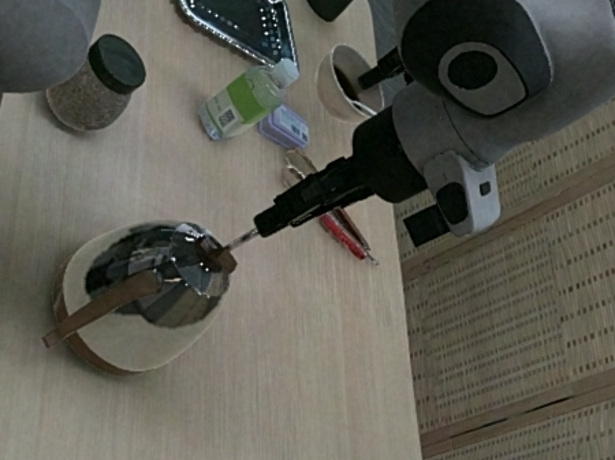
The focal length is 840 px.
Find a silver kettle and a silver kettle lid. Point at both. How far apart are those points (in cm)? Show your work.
Silver kettle: pixel (129, 315), depth ≈ 82.2 cm
Silver kettle lid: pixel (196, 240), depth ≈ 82.2 cm
Offset across the image ≈ 9.8 cm
Depth offset = 82.2 - 82.2 = 0.0 cm
Straight-line distance = √(offset across the image² + depth offset²) = √(9.8² + 0.0²) = 9.8 cm
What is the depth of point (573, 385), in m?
1.733
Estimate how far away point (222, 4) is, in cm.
131.8
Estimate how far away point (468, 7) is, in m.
0.521
